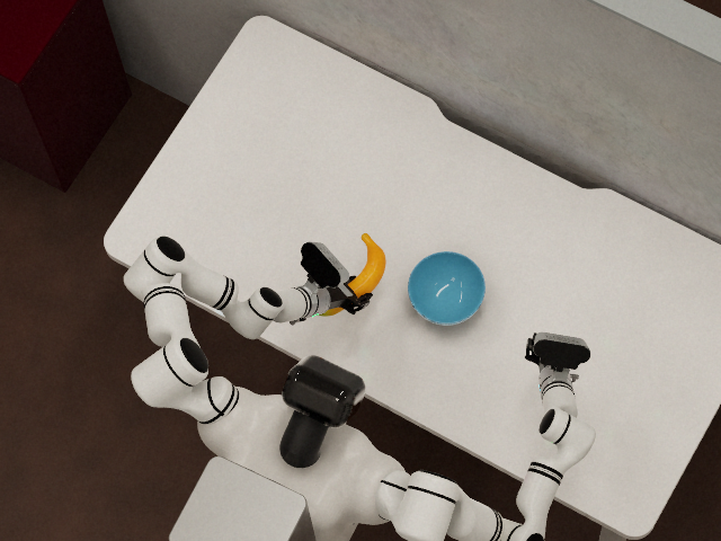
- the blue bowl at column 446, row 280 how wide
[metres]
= 0.14
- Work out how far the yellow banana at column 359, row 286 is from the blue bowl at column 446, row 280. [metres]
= 0.21
